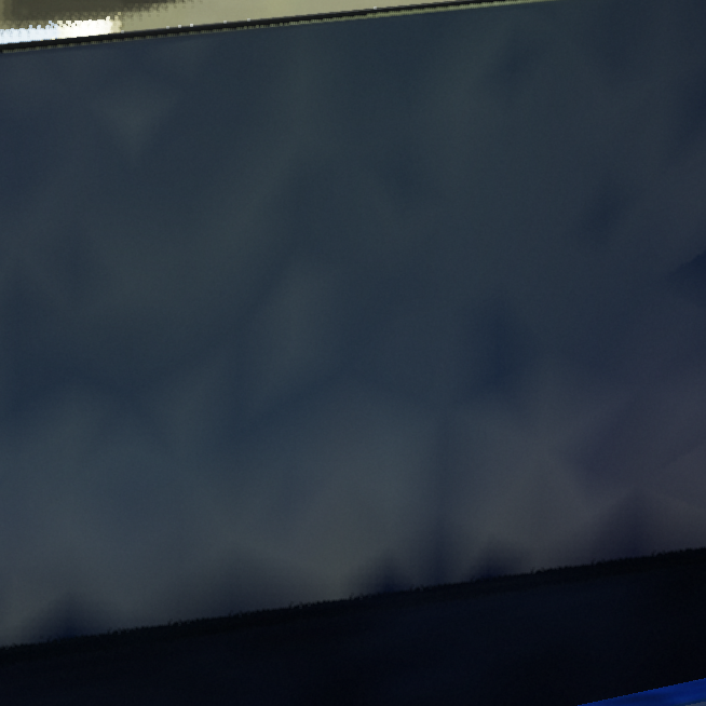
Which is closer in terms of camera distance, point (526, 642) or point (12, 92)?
point (12, 92)

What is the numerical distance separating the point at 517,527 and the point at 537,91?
0.166 m

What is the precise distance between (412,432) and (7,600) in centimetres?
16.9

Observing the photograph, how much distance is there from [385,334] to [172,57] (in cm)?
14.1

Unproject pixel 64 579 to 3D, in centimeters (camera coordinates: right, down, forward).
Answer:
(-10.1, 7.9, 138.8)

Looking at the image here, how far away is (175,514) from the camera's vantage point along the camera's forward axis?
140.5cm

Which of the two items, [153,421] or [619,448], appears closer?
[153,421]

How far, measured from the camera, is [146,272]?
1.374m

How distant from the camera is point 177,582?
1.413 m

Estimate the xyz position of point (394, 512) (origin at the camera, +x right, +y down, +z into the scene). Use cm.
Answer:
(1.5, 5.8, 145.5)

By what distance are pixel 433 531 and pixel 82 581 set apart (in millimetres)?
145

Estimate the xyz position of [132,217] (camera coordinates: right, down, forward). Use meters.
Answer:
(-0.076, -0.046, 1.366)

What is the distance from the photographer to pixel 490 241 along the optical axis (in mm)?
1446

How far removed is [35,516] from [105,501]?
0.090 ft

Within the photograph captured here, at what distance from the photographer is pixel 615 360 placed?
149.0 centimetres

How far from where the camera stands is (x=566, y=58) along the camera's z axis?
144.3 centimetres

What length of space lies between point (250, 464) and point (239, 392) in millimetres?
28

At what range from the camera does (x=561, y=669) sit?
1.514 m

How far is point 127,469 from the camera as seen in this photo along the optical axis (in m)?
1.390

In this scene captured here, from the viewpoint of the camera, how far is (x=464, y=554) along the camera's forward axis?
147.6 centimetres
